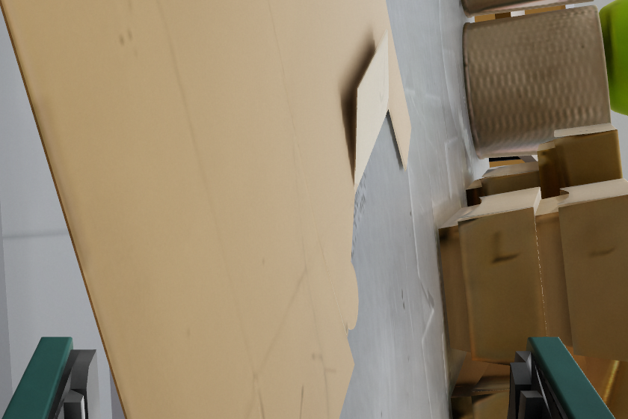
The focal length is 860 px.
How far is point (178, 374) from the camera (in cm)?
16.7
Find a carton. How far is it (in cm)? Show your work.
Location: (497, 277)
Endpoints: (443, 279), (541, 275)
Size in pixels = sqrt((541 - 443)**2 + (279 - 275)**2) = 98 px
Actual size ~ 5.6 cm
Distance = focal length * actual size / size in pixels = 860 * 5.6 / 98 = 49.1 cm
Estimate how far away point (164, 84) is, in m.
0.174
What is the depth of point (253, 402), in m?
0.202
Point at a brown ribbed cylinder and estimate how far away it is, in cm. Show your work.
Location: (508, 83)
Endpoints: (465, 93), (606, 73)
Size in pixels = sqrt((606 - 465)**2 + (93 - 73)**2) = 142 px
Actual size ~ 11.1 cm
Distance = focal length * actual size / size in pixels = 860 * 11.1 / 142 = 67.2 cm
